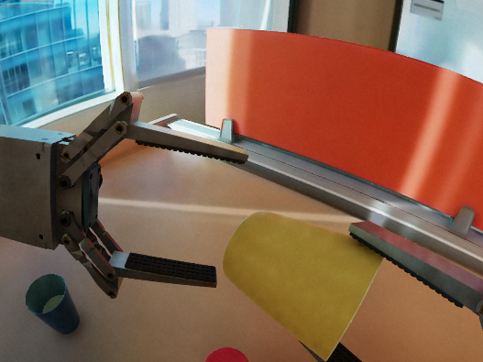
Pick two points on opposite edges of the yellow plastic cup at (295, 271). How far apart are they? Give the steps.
Actual span ≈ 6.0 cm
Edges: (268, 315), (324, 227)
Span in pixels = sqrt((324 - 268)^2 + (315 - 227)^2) = 104 px
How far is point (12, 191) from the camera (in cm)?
14.7
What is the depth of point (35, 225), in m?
0.16
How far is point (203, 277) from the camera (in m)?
0.21
